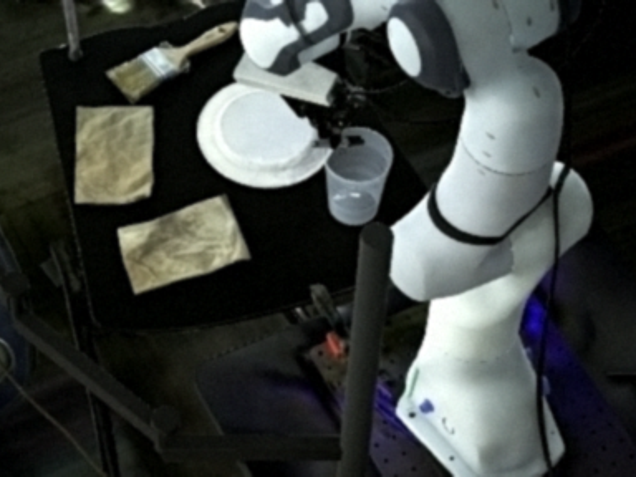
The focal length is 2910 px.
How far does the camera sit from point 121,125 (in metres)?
3.99

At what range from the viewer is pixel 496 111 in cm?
311.1

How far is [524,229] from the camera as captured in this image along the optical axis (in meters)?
3.32

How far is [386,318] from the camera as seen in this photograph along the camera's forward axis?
3.73 metres

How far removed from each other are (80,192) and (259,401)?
45.0 centimetres

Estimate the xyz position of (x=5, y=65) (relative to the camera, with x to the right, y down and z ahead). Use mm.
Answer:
(-532, -295, 4945)

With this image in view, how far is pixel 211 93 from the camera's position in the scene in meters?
4.04

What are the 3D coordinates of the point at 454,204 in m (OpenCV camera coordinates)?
(0.153, -0.038, 3.257)

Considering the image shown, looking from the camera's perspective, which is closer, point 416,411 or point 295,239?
point 416,411

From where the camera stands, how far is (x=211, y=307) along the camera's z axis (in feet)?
12.56

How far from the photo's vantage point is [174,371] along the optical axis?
459.7 centimetres

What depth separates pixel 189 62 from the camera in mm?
4063

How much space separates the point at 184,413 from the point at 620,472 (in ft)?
3.65

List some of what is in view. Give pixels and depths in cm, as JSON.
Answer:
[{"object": "beige rectangular sheet", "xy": [121, 149], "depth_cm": 396.9}, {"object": "paintbrush", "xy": [131, 77], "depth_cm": 403.2}]

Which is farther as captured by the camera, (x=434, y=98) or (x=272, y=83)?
(x=434, y=98)

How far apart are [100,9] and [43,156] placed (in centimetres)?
33.4

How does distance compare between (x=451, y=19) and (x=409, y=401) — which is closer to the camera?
(x=451, y=19)

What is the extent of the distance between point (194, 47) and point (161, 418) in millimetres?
1042
